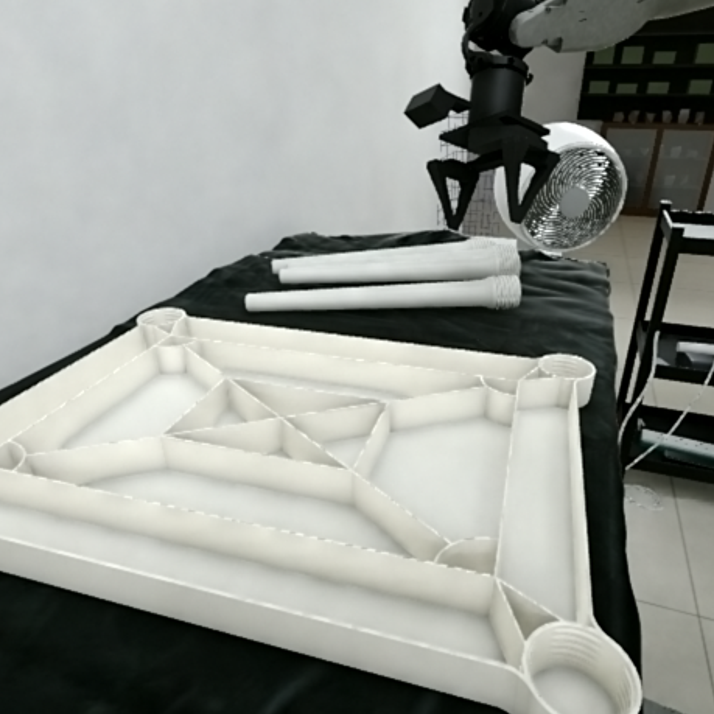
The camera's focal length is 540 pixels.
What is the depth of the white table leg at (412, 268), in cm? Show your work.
Real size ≈ 42.0 cm
Edge pixels: (280, 275), (520, 264)
Size in the image = √((520 − 280)² + (275 − 264)²) = 240 px
Distance = focal length × real size ÷ size in the image = 540 × 42.0 ÷ 240 = 94.5 cm
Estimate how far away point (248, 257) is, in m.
1.04
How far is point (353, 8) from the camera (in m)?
1.37
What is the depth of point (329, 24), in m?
1.26
